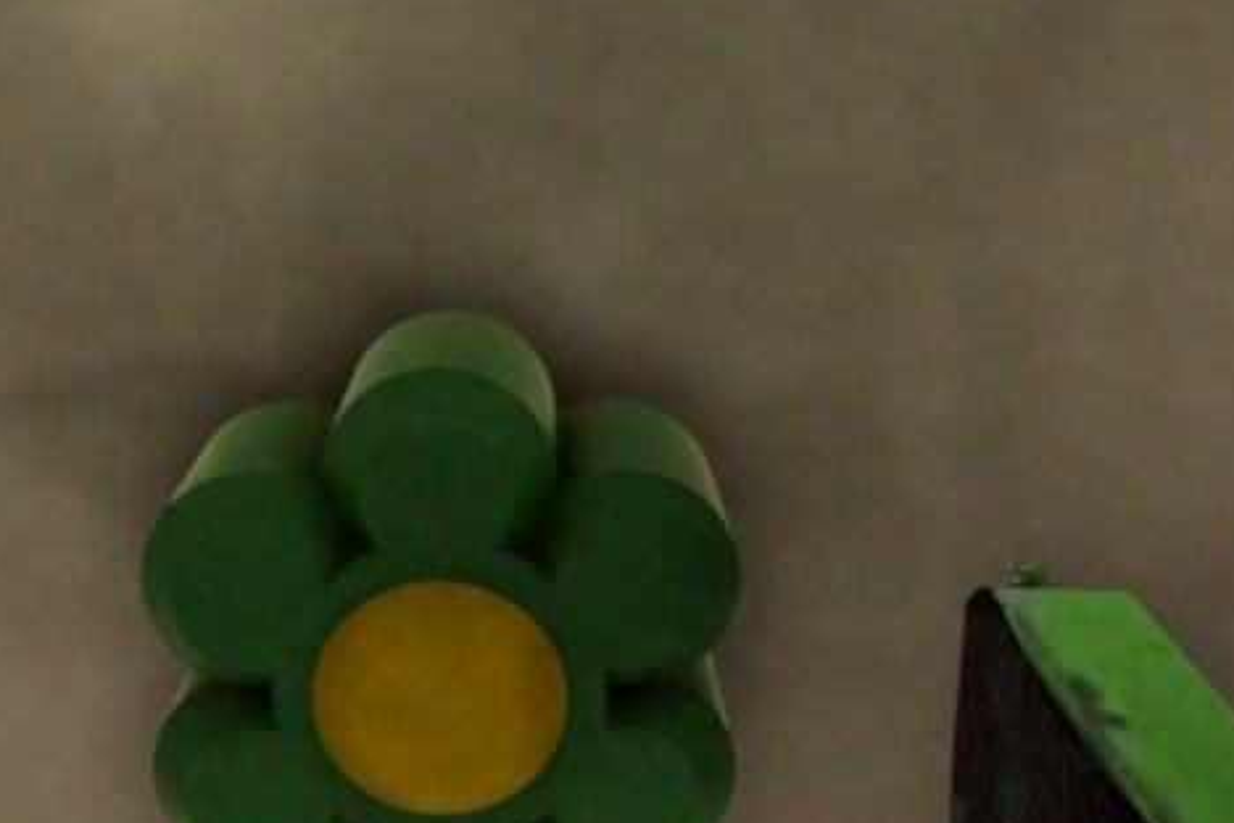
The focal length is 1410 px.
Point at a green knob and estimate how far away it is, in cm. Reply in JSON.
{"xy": [531, 615], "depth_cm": 8.2}
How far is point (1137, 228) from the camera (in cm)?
11.1
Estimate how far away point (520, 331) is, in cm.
11.2
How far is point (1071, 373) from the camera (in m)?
0.113
